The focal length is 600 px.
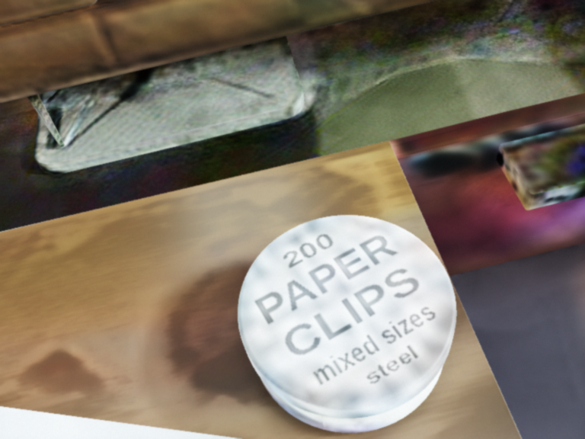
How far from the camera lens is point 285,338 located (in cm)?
28.7

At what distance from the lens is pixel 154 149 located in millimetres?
1005

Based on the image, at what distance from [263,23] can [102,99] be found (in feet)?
1.193

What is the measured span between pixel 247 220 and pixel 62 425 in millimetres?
158

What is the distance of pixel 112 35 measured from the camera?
2.723ft

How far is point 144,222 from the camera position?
0.393 metres

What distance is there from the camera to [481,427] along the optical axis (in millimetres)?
292

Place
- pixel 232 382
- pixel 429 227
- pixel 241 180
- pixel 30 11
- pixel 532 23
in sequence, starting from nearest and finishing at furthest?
pixel 232 382 < pixel 241 180 < pixel 429 227 < pixel 30 11 < pixel 532 23

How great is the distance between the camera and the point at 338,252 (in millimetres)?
313

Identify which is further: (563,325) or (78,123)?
(78,123)

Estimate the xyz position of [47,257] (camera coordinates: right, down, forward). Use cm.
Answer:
(-15.7, 2.4, 38.5)

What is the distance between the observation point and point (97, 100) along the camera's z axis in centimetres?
106.6

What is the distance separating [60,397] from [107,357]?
31 mm

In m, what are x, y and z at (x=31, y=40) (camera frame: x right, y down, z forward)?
(-0.352, -0.242, 0.809)

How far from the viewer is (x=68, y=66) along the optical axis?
2.797 ft

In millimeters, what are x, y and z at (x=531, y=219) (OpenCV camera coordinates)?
(201, 0, 504)

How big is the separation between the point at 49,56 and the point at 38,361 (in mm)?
612

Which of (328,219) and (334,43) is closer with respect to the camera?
(328,219)

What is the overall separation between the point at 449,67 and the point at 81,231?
83.2 centimetres

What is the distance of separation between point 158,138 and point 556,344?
0.703 metres

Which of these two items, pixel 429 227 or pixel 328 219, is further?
pixel 429 227

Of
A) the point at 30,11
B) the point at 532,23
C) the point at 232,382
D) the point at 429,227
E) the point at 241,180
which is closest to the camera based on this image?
the point at 232,382

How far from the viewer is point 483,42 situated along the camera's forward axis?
1091 millimetres
